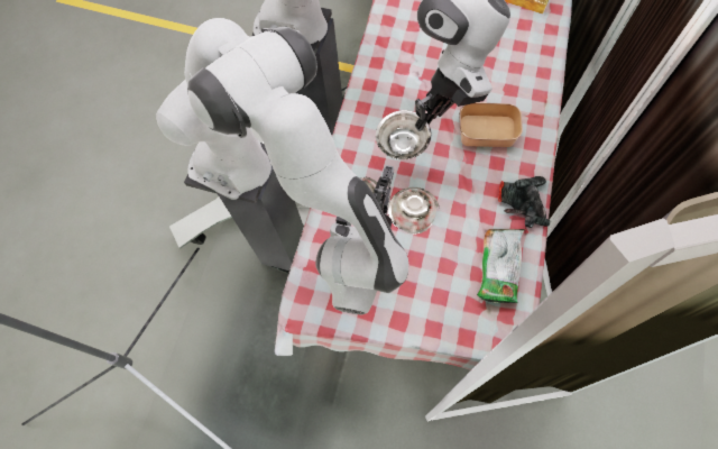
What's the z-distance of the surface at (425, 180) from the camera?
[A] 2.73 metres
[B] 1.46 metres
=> [B] 1.46 metres
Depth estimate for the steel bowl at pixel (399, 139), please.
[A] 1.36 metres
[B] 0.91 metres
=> [A] 1.36 metres
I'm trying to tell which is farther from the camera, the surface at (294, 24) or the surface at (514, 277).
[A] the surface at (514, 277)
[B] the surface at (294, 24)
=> [B] the surface at (294, 24)
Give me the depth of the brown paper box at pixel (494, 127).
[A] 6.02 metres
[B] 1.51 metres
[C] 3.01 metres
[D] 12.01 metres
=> [B] 1.51 metres
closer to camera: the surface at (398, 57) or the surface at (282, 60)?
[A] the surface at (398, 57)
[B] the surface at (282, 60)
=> [B] the surface at (282, 60)
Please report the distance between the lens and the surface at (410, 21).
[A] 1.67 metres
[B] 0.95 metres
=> [A] 1.67 metres
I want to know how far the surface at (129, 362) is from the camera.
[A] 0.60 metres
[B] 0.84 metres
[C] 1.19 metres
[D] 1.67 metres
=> [D] 1.67 metres
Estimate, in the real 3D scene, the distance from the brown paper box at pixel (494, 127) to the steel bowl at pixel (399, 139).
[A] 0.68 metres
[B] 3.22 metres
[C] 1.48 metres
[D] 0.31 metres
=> [D] 0.31 metres
